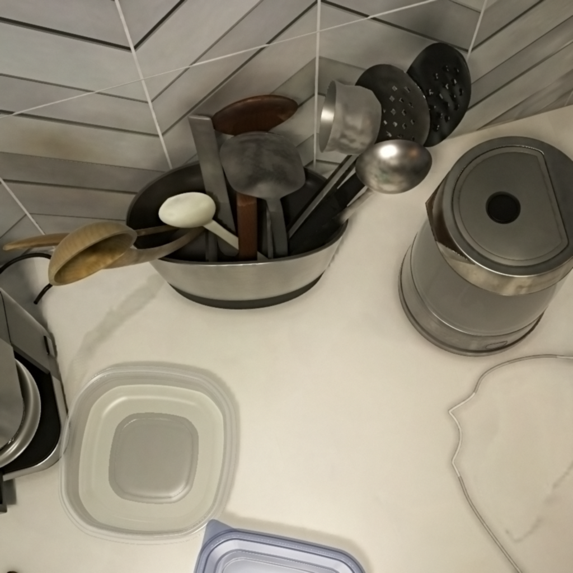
What distance is the metal utensil located at <347, 135> from the camera at?

77.1 centimeters

camera to the glass electric kettle located at <496, 249> distance pls

77.2 centimeters

Is the steel ladle located at <405, 173> further back in the scene than the clear food storage container located at <172, 437>?

no

Along the viewing direction, how far away is the wooden spoon located at <114, 242>?

73.4 centimeters

